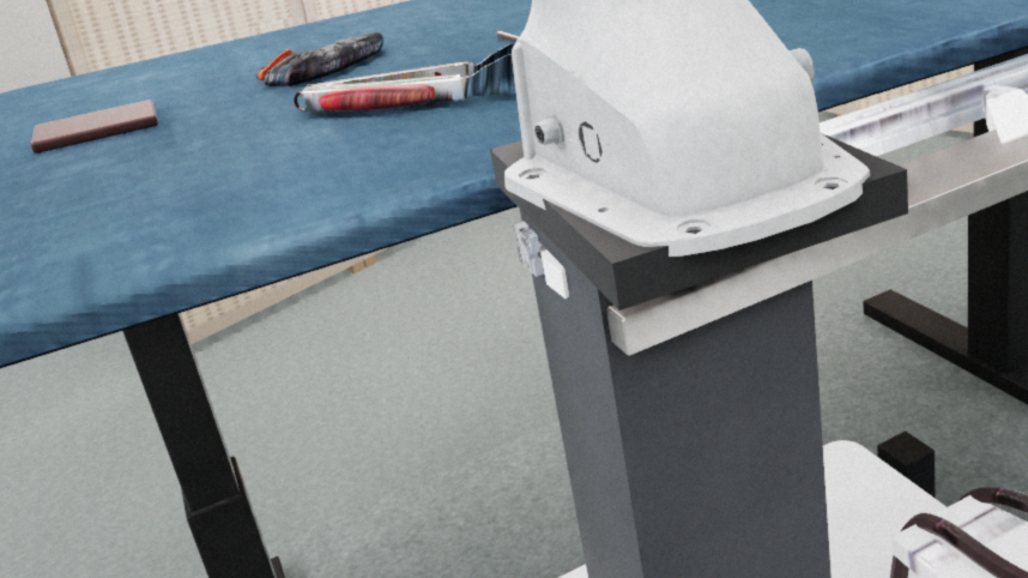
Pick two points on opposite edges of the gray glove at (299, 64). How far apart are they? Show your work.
Actual size ≈ 13.4 cm
Edges: (255, 74), (379, 49)
Size in the image = √((379 − 255)² + (74 − 49)²) = 126 px
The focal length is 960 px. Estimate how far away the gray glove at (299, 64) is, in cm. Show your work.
Distance from the camera = focal length × actual size ÷ size in the image = 960 × 13.4 ÷ 126 = 102.1 cm
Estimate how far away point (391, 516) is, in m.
1.472
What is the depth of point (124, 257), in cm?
61.8
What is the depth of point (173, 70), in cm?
114.4
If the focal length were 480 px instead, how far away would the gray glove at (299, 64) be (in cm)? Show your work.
Distance from the camera = focal length × actual size ÷ size in the image = 480 × 13.4 ÷ 126 = 51.0 cm
